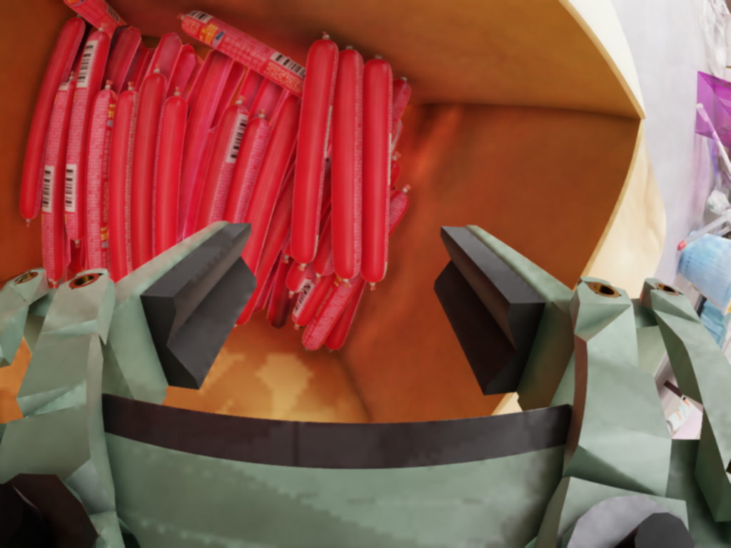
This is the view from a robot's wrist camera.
Point <580, 10> and the red sausage seen at <341, 237> sit about 16 cm from each other.
In this photo, of the red sausage seen at <341, 237> and point <470, 5>, the more distant one is the red sausage seen at <341, 237>.
Checking point <580, 10> against point <541, 225>, the farther from the camera turns out to be point <541, 225>.
